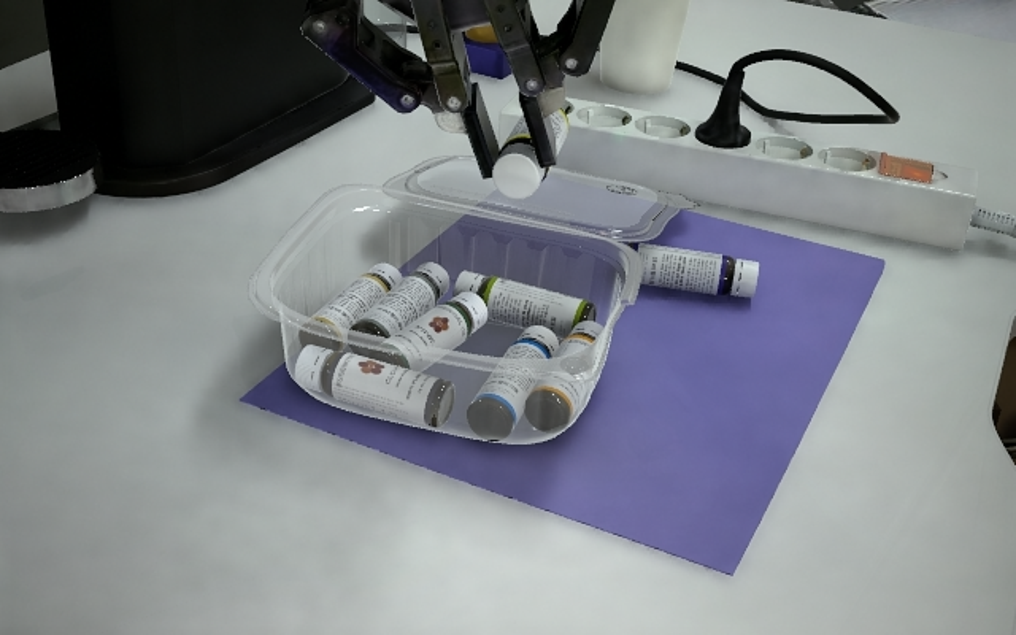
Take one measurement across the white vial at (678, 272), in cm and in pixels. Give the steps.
Real span ~ 2.3 cm
Edges: (676, 288), (682, 249)
Apparent span = sqrt((682 - 676)**2 + (288 - 249)**2) = 39 px
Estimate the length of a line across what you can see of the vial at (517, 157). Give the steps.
Real span ~ 2.3 cm
Edges: (501, 147), (546, 176)
Apparent span = sqrt((546 - 501)**2 + (176 - 147)**2) = 54 px
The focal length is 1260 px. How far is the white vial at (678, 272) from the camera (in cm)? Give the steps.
Distance = focal length * real span / apparent span = 1260 * 2.3 / 39 = 74.3 cm
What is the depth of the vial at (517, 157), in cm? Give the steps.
Distance = focal length * real span / apparent span = 1260 * 2.3 / 54 = 53.7 cm
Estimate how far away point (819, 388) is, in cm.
67.0
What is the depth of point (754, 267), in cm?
73.2
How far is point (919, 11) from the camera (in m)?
1.878
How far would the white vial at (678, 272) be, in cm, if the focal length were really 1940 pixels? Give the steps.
Distance = focal length * real span / apparent span = 1940 * 2.3 / 39 = 114.4 cm
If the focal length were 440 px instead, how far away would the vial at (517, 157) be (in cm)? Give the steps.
Distance = focal length * real span / apparent span = 440 * 2.3 / 54 = 18.7 cm
